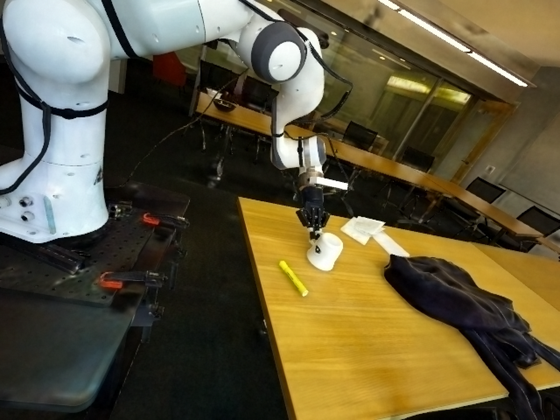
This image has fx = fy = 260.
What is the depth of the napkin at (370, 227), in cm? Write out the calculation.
Actual span ≈ 12.1 cm
Opposite edges: (355, 224), (381, 230)
Span in pixels = √((381 − 355)² + (230 − 224)²) = 27 px
Distance = focal length × actual span ÷ span in pixels = 260 × 12.1 ÷ 27 = 116.5 cm
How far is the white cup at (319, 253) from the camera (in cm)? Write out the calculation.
Actual span ≈ 11.2 cm
Opposite edges: (314, 265), (330, 233)
Span in pixels = √((330 − 314)² + (265 − 233)²) = 36 px
Distance = focal length × actual span ÷ span in pixels = 260 × 11.2 ÷ 36 = 80.9 cm
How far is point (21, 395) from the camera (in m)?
0.33
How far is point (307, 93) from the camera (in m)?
0.63
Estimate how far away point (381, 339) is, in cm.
66.4
